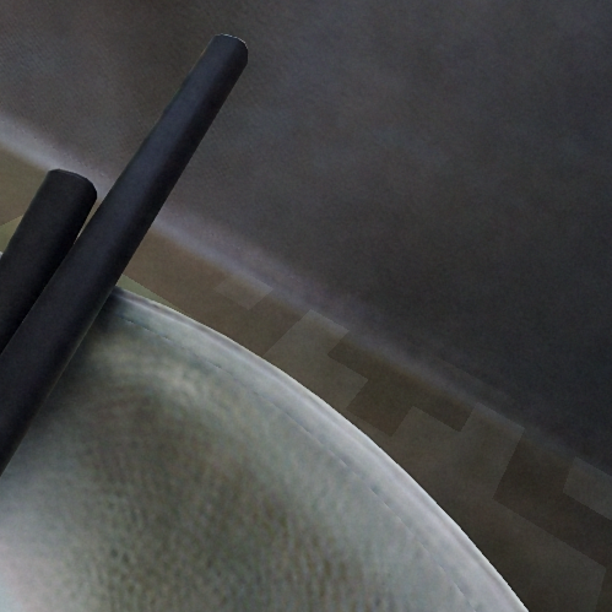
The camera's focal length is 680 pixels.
(1) When you look at this photo, can you tell me which of the two, pixel (253, 185) or pixel (439, 509), is positioned farther away from the camera that took it?
Solution: Pixel (253, 185).
(2) Note to self: check how much farther pixel (23, 153) is from the camera than pixel (558, 294).
Solution: 3.3in.
(3) How far off is pixel (253, 185) from pixel (520, 117)?
Solution: 3.8in.
(4) How far is pixel (238, 129) from where the picture was taken?
Solution: 9.3in.
(5) Is pixel (520, 117) set back farther from the camera than pixel (6, 11)? Reply YES or NO.
Solution: NO.
